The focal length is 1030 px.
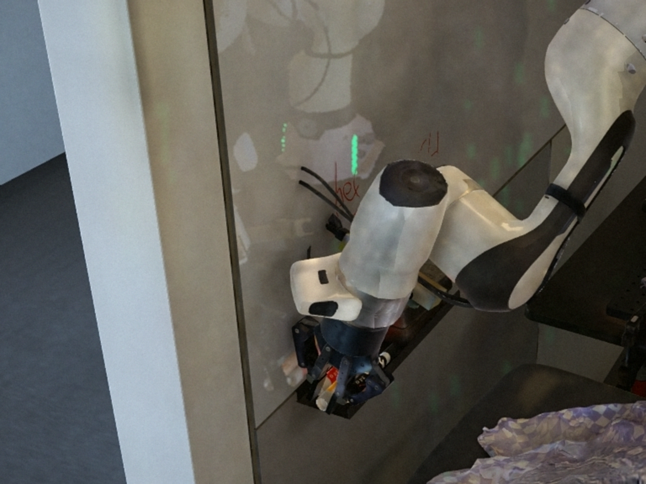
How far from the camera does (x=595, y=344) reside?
2.560m

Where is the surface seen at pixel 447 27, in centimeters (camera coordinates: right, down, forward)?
(17.0, -29.5, 141.2)

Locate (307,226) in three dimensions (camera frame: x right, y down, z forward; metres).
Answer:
(-0.018, -0.018, 1.211)

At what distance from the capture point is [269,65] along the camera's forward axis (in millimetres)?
1069

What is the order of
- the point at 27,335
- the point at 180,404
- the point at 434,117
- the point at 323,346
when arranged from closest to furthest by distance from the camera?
1. the point at 180,404
2. the point at 323,346
3. the point at 434,117
4. the point at 27,335

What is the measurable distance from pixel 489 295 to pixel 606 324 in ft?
1.915

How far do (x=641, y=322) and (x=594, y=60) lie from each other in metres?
0.570

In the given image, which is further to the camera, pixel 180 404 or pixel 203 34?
pixel 180 404

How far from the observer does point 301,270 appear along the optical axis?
3.674ft

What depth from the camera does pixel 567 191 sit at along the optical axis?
1.060 m

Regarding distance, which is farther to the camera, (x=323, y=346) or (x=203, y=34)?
(x=323, y=346)

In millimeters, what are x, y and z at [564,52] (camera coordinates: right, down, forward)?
(256, -201, 1090)

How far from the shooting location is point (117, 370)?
112.4cm

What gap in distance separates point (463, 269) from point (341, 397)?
9.73 inches

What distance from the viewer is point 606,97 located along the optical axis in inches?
42.07

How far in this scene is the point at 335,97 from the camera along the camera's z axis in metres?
1.198

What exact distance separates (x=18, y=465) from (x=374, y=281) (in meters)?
1.756

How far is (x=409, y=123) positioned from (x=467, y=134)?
206 mm

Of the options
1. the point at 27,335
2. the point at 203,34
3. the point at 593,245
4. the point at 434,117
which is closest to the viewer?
the point at 203,34

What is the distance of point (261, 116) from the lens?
107.7 centimetres

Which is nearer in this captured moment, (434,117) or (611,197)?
(434,117)

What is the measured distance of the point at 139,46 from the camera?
2.939ft

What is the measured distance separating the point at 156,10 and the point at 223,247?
0.274 metres
